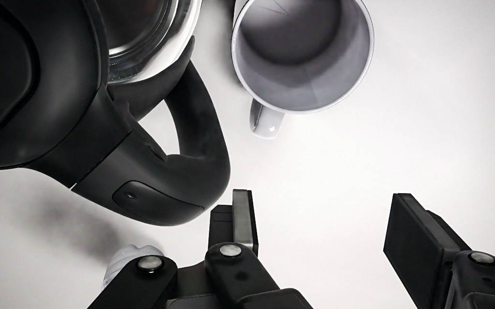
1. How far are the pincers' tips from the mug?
222 mm away.
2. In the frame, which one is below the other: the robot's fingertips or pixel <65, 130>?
In the frame, the robot's fingertips are below pixel <65, 130>.
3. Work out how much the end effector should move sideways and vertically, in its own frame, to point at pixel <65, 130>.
In the gripper's frame, pointing the fingers straight at pixel <65, 130> calls for a shift of 96 mm left and 19 mm up.
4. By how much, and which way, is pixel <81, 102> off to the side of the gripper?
Something like 88 mm left.
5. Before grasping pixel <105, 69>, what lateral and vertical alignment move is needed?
Move 79 mm left and 43 mm up to align with pixel <105, 69>.
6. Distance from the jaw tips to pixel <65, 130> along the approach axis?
Close to 44 mm.
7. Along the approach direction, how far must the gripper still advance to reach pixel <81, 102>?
Approximately 42 mm.
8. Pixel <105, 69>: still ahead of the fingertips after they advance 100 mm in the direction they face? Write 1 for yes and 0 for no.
0
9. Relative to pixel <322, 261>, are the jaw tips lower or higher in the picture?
In the picture, the jaw tips appear higher than pixel <322, 261>.
